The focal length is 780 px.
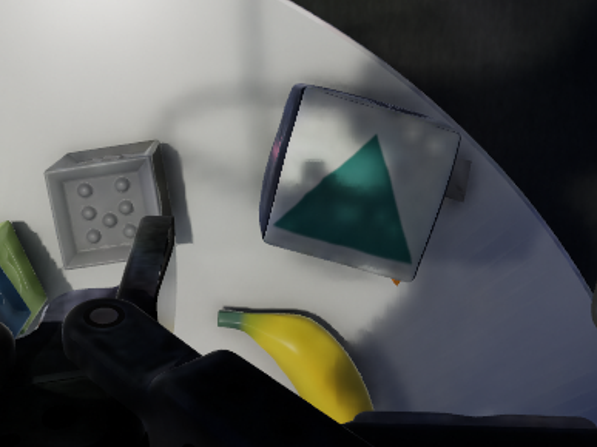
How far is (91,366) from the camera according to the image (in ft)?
0.341

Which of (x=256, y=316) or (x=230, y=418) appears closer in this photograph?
(x=230, y=418)

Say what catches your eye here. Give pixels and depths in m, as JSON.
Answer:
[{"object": "yellow banana", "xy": [306, 353], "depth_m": 0.440}, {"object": "gray cube", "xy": [85, 230], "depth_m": 0.395}, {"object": "white toy cube", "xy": [321, 207], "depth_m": 0.370}]

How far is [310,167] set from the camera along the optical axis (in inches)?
14.42

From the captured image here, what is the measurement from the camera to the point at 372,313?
18.65 inches

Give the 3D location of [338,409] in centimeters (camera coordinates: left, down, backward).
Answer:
(-2.2, 10.5, -44.8)

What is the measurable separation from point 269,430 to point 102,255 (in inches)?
12.92

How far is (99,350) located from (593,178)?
1.236 metres

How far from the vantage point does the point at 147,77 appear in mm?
426

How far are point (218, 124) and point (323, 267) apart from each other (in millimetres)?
105

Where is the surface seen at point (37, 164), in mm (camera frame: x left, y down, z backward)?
(150, -34, -434)

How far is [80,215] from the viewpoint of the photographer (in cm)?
39.3

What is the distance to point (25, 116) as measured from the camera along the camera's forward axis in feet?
1.399

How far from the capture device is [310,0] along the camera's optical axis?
113.8 centimetres

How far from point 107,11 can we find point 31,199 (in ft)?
0.384

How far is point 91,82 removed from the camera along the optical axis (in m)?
0.425

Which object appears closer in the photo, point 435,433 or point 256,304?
point 435,433
